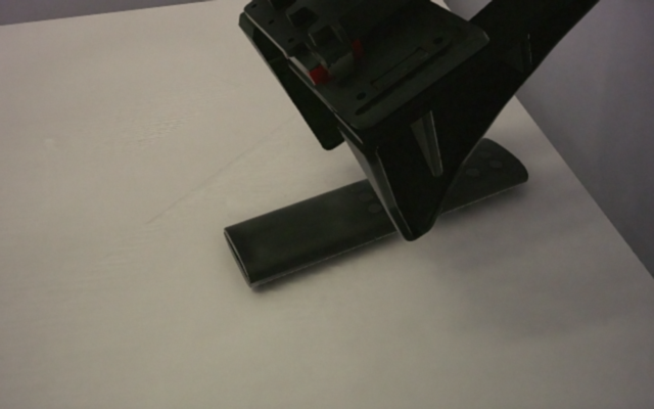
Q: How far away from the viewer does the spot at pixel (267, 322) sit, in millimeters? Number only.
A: 251
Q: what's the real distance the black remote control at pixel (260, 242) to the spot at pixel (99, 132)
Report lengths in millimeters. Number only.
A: 188
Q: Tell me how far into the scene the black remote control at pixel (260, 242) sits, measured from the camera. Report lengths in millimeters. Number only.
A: 270
